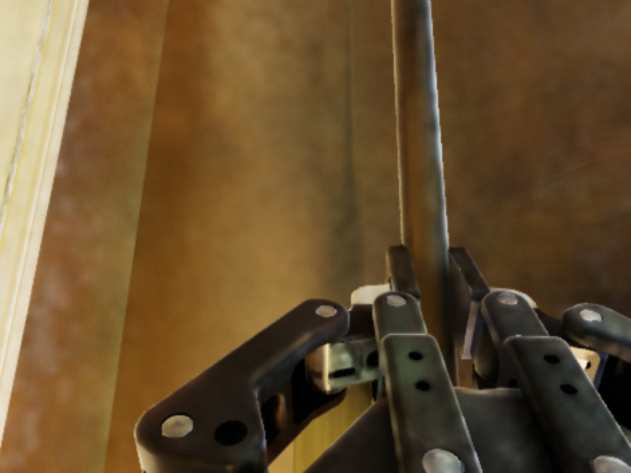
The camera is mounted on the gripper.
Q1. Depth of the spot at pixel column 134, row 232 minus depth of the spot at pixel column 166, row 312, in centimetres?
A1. Around 16.5 cm.

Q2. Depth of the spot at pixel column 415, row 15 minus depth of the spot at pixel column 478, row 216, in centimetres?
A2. Around -29.9 cm.

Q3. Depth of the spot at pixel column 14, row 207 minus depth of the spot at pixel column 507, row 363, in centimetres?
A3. Around 75.0 cm.

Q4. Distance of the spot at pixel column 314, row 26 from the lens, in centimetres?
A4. Around 78.6 cm.

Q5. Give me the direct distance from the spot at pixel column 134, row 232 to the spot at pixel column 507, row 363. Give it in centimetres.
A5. Around 100.9 cm.

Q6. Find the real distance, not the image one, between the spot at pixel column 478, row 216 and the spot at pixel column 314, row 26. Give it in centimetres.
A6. Around 46.0 cm.

